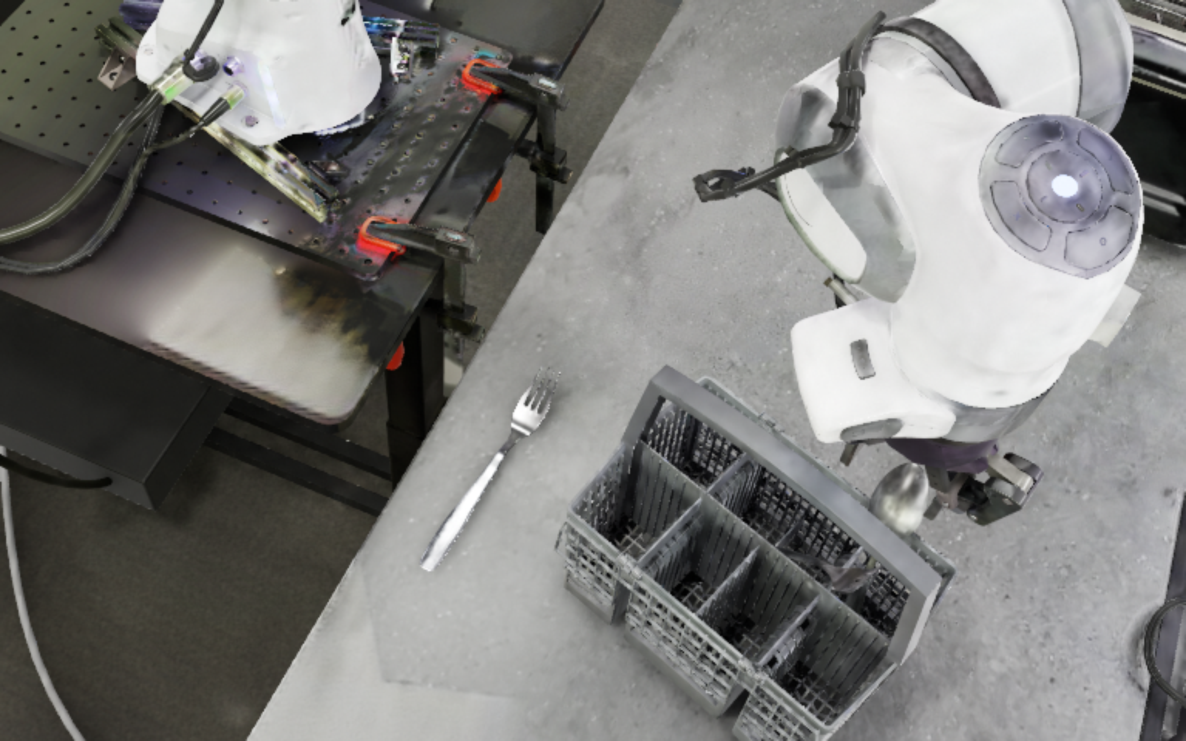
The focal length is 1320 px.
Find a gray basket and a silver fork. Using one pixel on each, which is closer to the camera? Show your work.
Gray basket: pixel (725, 558), depth ≈ 90.8 cm
Silver fork: pixel (524, 417), depth ≈ 102.4 cm
Compare the depths: 90.8 < 102.4
Closer to the camera: gray basket
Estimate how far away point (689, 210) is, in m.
1.156
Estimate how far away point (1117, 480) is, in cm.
104.1
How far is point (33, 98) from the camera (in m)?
1.227
